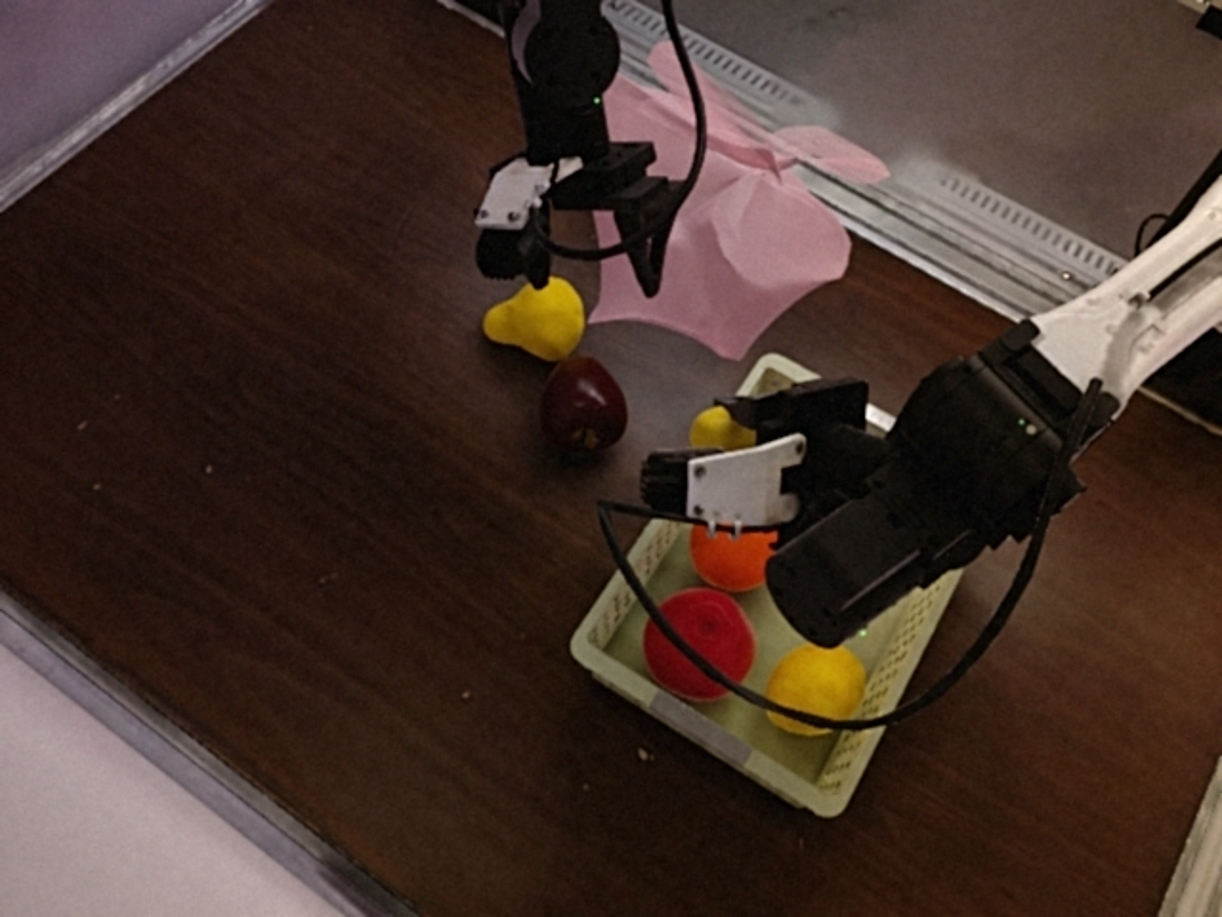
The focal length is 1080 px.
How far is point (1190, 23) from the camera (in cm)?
120.8
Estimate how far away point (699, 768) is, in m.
0.791
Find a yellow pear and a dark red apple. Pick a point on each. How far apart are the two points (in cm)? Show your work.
Yellow pear: at (543, 327), depth ≈ 89.0 cm
Dark red apple: at (587, 402), depth ≈ 84.5 cm
Gap across the image ≈ 7.3 cm
Depth gap = 89.0 − 84.5 = 4.5 cm
Distance = √(gap across the image² + depth gap²) = √(7.3² + 4.5²) = 8.6 cm
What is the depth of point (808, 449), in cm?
63.5
